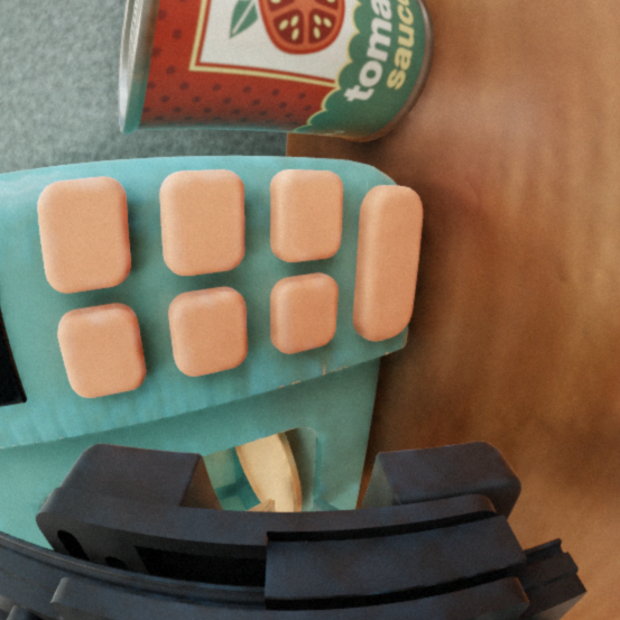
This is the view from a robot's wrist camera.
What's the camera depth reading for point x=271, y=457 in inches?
6.4 inches

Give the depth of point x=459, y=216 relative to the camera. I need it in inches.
3.8 inches

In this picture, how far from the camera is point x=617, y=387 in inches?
2.5 inches

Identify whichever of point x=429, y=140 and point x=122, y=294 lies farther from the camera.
point x=429, y=140

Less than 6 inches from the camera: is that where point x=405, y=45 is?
yes

